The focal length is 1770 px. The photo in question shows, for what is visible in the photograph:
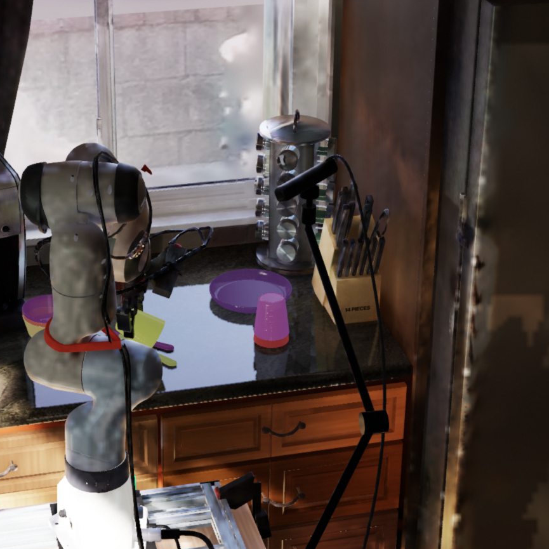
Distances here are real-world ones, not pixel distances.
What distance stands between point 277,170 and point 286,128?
9.7 centimetres

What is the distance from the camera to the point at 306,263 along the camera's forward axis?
4.098 metres

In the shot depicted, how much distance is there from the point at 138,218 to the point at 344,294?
59.4 centimetres

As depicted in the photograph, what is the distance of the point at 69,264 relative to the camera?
2997 millimetres

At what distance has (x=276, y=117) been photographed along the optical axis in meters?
4.054

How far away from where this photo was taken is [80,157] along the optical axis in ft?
10.233

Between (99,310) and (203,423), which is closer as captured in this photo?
(99,310)

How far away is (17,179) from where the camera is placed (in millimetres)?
3737

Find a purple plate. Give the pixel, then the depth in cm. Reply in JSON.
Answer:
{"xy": [237, 288], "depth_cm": 401.5}

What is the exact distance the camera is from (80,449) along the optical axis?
10.519 ft

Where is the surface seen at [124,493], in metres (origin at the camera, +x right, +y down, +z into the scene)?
(-0.276, 0.402, 3.246)

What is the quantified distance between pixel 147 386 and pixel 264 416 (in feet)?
2.078

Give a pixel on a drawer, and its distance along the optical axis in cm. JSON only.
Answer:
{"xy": [306, 417], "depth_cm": 375.3}

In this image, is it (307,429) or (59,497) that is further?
(307,429)

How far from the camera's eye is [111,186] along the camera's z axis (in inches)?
118.90

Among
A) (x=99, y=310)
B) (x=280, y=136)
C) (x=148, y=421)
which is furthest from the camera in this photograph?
(x=280, y=136)

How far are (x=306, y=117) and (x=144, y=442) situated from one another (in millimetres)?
873

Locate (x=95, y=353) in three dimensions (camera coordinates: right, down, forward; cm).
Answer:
(-31.7, 14.1, 313.6)

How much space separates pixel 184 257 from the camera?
140.64 inches
